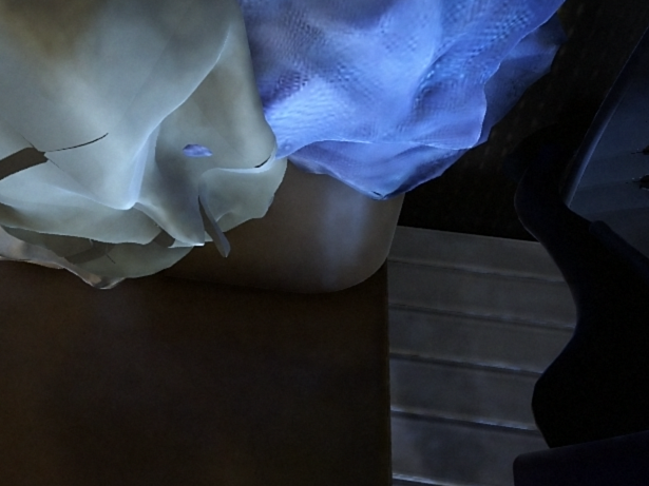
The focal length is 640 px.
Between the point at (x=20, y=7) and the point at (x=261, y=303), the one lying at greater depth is the point at (x=261, y=303).
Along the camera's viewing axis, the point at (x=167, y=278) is 578 millimetres out.
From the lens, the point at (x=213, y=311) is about 556 millimetres away.
